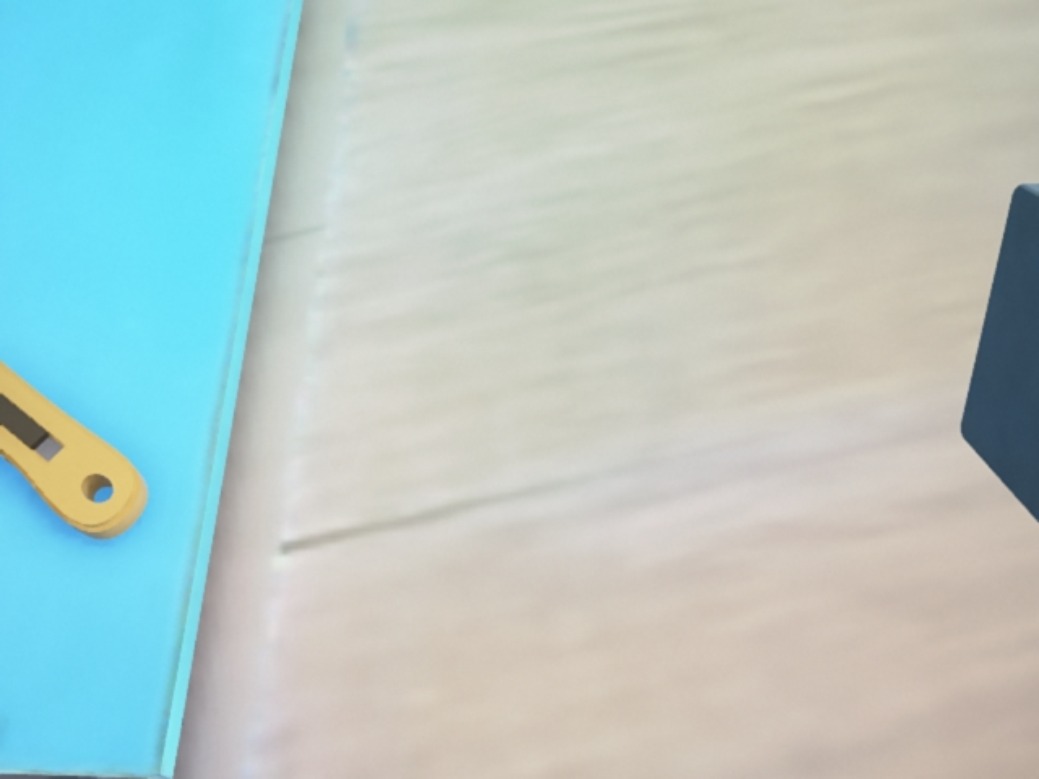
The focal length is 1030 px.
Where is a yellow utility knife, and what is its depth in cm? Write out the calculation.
Pixel: (31, 435)
Opposite edges: (33, 486), (80, 424)
Apparent span = √((80 − 33)² + (486 − 424)²) = 78 px
Real span ≈ 2.0 cm
Depth = focal length × real span / apparent span = 1030 × 2.0 / 78 = 26.4 cm
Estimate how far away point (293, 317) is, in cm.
32.5
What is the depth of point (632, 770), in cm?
27.0
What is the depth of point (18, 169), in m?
0.322
